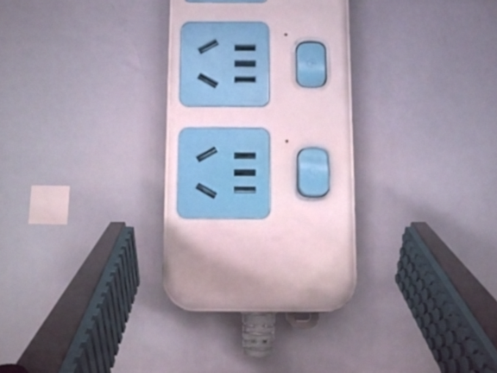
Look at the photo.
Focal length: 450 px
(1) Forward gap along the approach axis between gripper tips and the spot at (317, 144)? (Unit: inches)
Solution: About 0.7 inches.
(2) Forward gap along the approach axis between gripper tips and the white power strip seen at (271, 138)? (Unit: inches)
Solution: About 0.8 inches.
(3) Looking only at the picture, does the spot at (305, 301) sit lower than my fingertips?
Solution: Yes.
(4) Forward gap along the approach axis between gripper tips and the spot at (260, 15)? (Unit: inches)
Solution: About 1.8 inches.
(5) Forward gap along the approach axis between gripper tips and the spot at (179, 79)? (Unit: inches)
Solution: About 1.3 inches.
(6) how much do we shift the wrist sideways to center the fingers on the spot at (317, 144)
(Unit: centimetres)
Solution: It's 2.0 centimetres right.
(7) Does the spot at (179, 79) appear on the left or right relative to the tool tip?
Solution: I'm going with left.
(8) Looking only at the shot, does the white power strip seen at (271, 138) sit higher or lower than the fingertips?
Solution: The white power strip seen at (271, 138) is higher in the shot.
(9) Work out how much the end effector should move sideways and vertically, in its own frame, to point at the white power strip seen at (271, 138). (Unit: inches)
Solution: It's 0.1 inches right and 1.1 inches up in the gripper's frame.
